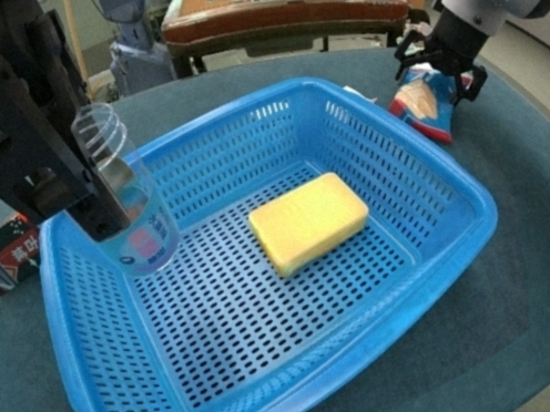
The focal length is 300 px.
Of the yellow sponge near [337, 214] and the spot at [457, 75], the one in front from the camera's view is the yellow sponge near [337, 214].
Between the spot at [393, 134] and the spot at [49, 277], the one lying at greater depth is the spot at [393, 134].
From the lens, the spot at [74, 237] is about 25 cm away.
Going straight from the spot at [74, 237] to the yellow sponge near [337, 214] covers 26 cm.
